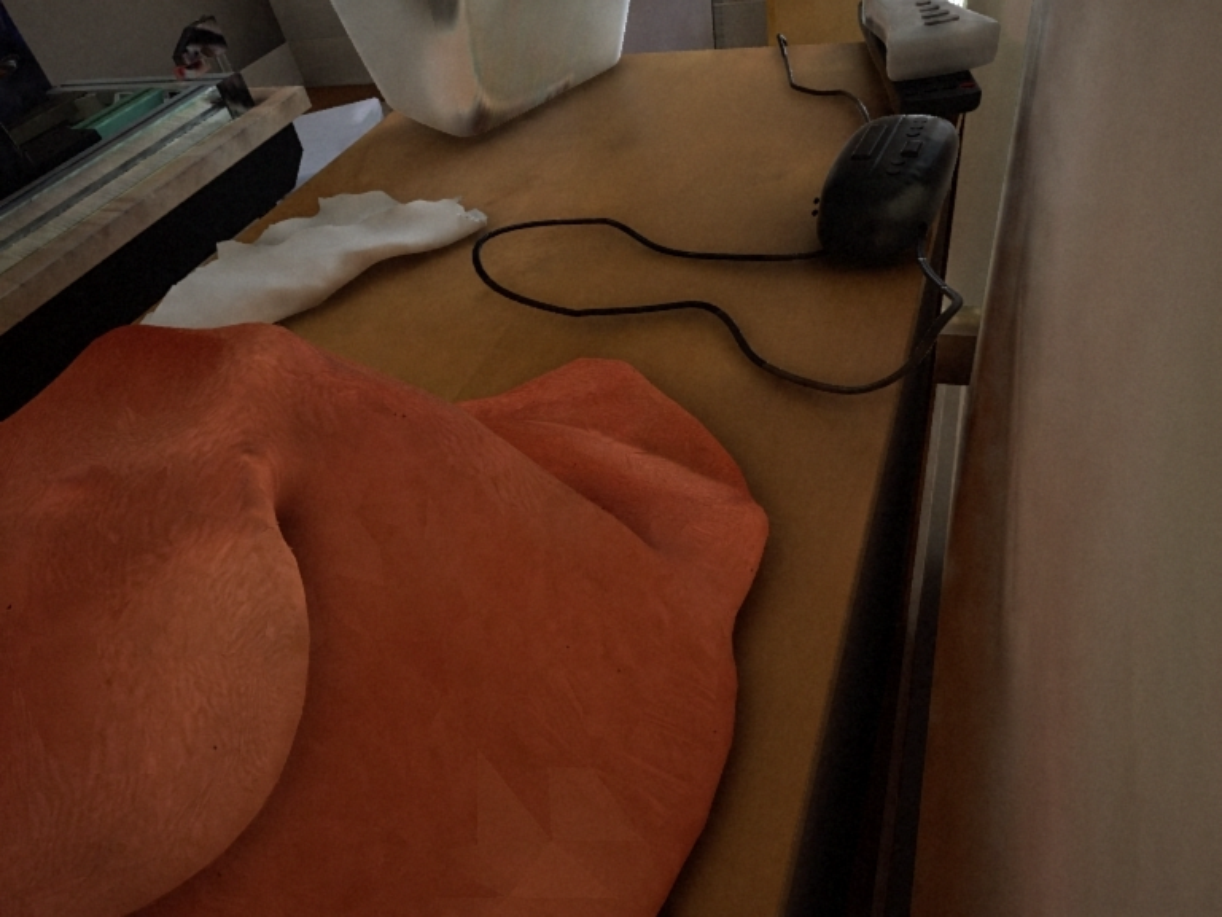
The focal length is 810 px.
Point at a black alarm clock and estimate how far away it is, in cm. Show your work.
Pixel: (875, 171)
Edge pixels: (835, 159), (938, 211)
Apparent size = √((938 − 835)² + (211 − 159)²) = 115 px
Physical size ≈ 6.0 cm
Distance = focal length × physical size / apparent size = 810 × 6.0 / 115 = 42.3 cm
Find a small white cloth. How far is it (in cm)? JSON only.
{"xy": [306, 253], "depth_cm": 50.2}
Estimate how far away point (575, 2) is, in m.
0.62
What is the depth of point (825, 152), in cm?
52.2
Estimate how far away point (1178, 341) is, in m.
0.13
